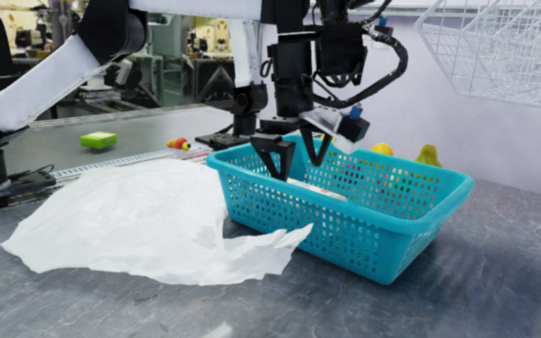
> The white wire basket @ x=533, y=17 and the white crumpled sheet @ x=74, y=224: which of them is farther from the lens? Reply in plain English.
The white crumpled sheet is further.
> The teal plastic basket @ x=394, y=238 and the surface at x=490, y=246: which of them is farther from the lens? Reply in plain English.
The surface at x=490, y=246 is further.
> The surface at x=377, y=298 and the surface at x=107, y=115: which of them is farther from the lens? Reply in plain English.
The surface at x=107, y=115 is further.
> The surface at x=396, y=313 and the surface at x=449, y=22: which of them is farther from the lens? Reply in plain English.
The surface at x=449, y=22 is further.
> The surface at x=358, y=322 and the surface at x=442, y=148: which of them is farther from the lens? Reply in plain English.
The surface at x=442, y=148 is further.
> Measure the surface at x=449, y=22 to the teal plastic basket @ x=394, y=238, straight line. I need it in centimetres. Reply in plain English.
About 76.1 cm.
